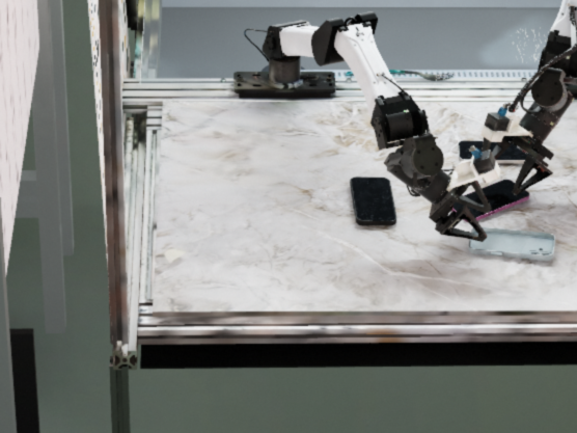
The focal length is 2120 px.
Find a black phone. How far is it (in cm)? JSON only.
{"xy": [366, 193], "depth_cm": 386.5}
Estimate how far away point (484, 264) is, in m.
3.71
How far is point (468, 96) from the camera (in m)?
4.20
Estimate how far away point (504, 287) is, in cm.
364.8
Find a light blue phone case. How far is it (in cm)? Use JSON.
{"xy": [509, 245], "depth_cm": 375.0}
